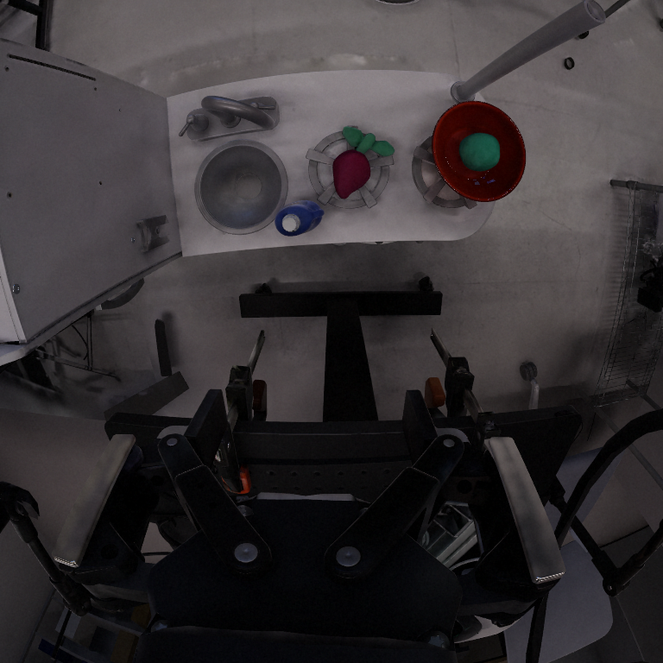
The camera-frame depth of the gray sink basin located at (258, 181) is 0.577 meters.
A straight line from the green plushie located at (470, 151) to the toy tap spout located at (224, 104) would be 0.346 meters long.
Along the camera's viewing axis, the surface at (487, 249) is 0.988 meters out.
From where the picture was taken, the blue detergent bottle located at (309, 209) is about 0.469 meters away.
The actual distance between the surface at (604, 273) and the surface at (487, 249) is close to 0.555 meters.
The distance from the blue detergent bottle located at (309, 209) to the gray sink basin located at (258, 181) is 0.179 meters.
